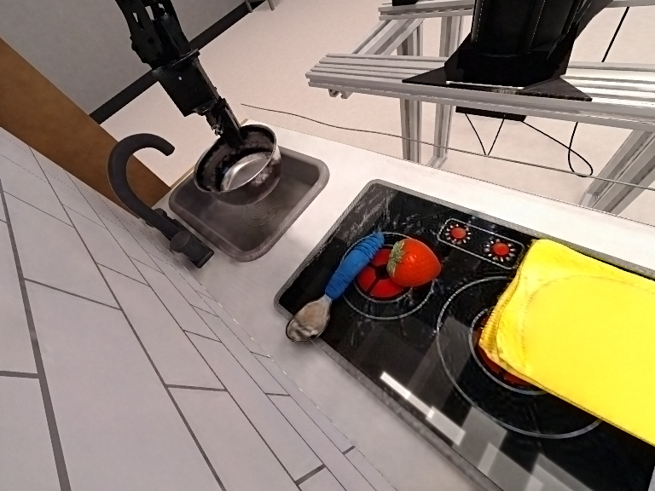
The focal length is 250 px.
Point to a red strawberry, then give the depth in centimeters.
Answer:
(410, 268), 19.9 centimeters

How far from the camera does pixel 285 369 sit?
0.23 m

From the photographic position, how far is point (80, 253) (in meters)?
0.14

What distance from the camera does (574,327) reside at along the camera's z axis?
0.18 m

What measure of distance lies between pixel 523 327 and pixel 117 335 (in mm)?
240

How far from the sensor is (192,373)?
0.11m

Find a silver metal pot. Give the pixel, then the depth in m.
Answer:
(240,175), 0.374 m

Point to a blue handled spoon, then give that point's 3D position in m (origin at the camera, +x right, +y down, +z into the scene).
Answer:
(315, 326), at (-0.011, 0.074, 0.234)

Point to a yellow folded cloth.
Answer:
[562,307]

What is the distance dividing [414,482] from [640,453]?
0.13 m

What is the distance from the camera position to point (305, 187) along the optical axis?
0.42 m

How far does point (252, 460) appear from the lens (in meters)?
0.09

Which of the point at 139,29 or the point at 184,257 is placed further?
the point at 184,257

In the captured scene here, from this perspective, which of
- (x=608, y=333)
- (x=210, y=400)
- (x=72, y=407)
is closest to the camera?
(x=72, y=407)

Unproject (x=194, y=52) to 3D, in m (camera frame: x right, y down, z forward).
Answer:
(-0.146, -0.211, 0.278)

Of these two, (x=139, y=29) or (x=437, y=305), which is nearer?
(x=437, y=305)

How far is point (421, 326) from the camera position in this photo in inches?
8.24

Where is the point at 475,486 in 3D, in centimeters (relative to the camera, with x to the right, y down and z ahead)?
(9.2, 14.9, 15.8)

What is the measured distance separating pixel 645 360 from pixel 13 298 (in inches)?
12.09

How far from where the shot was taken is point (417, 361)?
19.7cm

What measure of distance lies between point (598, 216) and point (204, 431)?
316 millimetres
